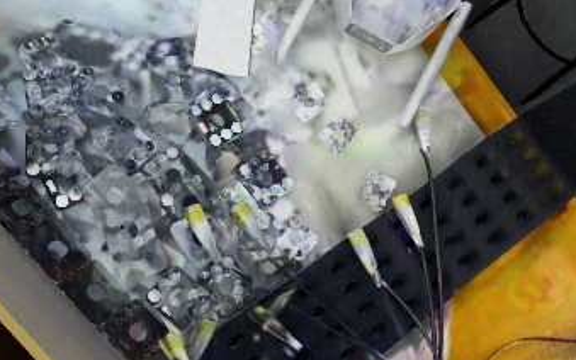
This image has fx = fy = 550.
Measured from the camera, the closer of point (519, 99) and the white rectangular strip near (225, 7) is the white rectangular strip near (225, 7).
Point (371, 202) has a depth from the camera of 52cm.
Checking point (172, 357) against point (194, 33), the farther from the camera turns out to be point (194, 33).
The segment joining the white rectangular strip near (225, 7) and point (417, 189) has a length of 26cm.
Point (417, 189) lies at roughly 53cm from the camera.
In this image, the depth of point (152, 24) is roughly 52cm.
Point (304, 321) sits 46cm from the camera.
